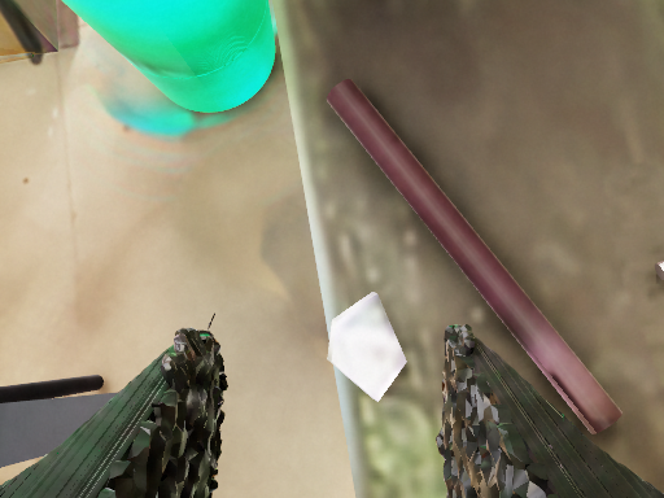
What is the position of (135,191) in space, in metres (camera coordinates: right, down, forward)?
(-0.285, -0.084, 0.967)

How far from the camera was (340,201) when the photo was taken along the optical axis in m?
0.156

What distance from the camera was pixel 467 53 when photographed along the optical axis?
160 millimetres

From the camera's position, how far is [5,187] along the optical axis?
3.225 feet

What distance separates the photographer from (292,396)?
90.0 centimetres

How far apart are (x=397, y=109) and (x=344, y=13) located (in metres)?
0.028

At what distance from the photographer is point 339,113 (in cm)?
15.4

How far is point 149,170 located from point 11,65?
11.12 inches

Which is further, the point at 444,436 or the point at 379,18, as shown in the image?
the point at 379,18

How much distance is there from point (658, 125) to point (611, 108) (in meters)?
0.011

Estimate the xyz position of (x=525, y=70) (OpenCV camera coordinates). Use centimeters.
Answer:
(4.6, -4.2, 15.7)

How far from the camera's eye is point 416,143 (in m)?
0.157

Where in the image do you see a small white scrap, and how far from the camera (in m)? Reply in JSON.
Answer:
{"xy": [379, 352], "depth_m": 0.147}

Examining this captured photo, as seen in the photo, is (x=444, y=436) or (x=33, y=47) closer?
(x=444, y=436)

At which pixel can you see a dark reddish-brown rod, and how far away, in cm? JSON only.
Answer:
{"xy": [397, 162], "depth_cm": 14.8}

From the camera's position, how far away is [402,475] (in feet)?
0.473

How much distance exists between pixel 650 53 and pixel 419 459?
0.351 ft

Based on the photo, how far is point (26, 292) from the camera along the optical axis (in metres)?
0.953

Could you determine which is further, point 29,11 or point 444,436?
point 29,11
